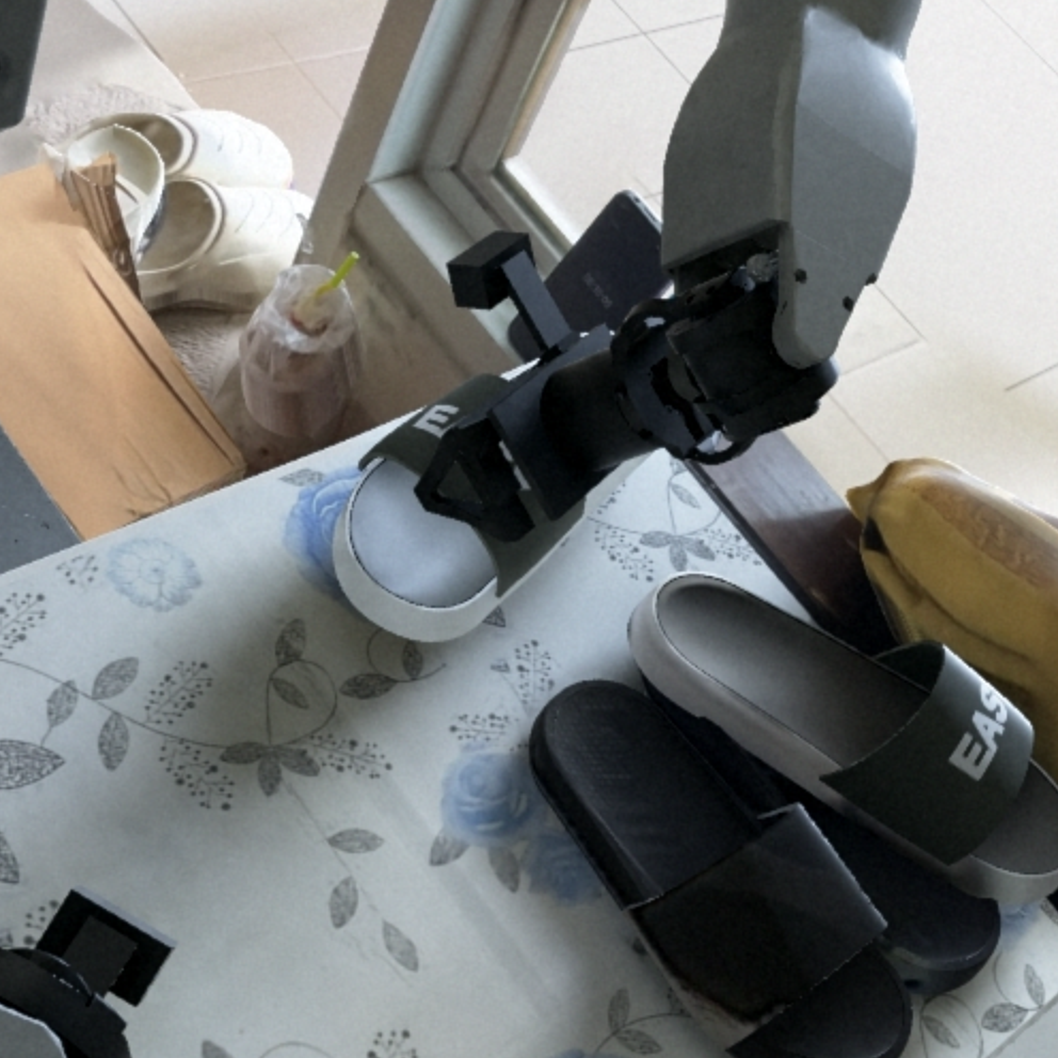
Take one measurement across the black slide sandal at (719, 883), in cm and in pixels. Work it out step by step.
Real size: about 10.8 cm
Endpoints: (641, 940), (810, 819)
Size in the image = sqrt((810 - 641)^2 + (940 - 819)^2) = 208 px
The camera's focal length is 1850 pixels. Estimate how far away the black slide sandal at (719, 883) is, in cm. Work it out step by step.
Depth = focal length * real size / size in the image = 1850 * 10.8 / 208 = 96.1 cm
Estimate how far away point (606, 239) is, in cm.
143.4
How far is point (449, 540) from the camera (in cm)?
103.6
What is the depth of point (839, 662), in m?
1.094
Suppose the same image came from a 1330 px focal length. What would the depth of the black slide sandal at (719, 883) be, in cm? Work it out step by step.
Depth = focal length * real size / size in the image = 1330 * 10.8 / 208 = 69.1 cm
